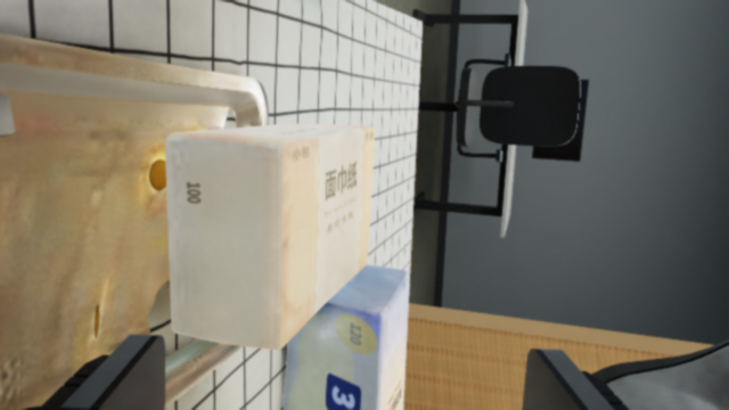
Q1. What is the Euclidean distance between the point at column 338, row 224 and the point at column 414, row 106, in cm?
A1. 70.2 centimetres

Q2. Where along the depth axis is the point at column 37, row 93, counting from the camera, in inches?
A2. 10.0 inches

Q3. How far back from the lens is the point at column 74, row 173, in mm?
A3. 278 millimetres

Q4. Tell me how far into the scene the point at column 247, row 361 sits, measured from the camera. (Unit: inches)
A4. 18.7 inches

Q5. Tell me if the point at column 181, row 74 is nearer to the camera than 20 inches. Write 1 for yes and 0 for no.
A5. 1

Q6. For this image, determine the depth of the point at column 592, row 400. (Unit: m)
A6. 0.115 metres

